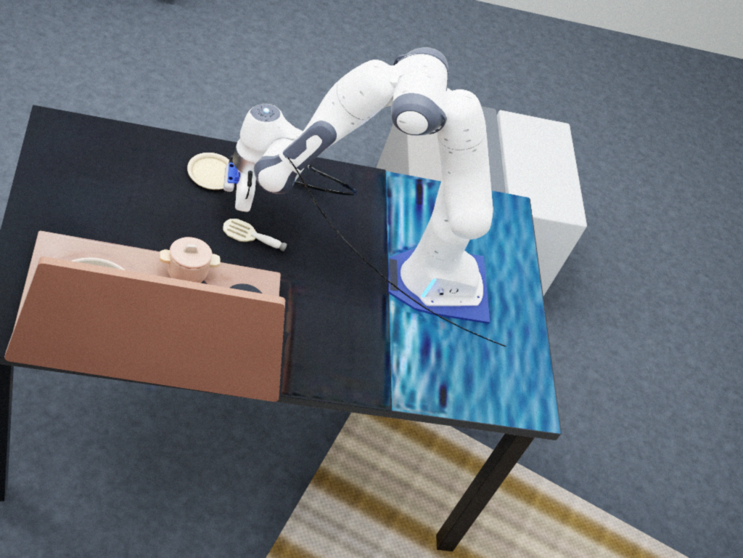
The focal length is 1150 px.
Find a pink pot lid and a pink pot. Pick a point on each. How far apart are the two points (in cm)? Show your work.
Pink pot lid: at (188, 254), depth ≈ 267.3 cm
Pink pot: at (178, 269), depth ≈ 266.6 cm
Gap in the image plane ≈ 4.2 cm
Depth gap = 267.3 - 266.6 = 0.7 cm
Distance = sqrt(gap in the image plane^2 + depth gap^2) = sqrt(4.2^2 + 0.7^2) = 4.3 cm
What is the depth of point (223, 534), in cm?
319.8
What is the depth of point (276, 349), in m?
2.47
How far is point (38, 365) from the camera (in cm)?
252.0
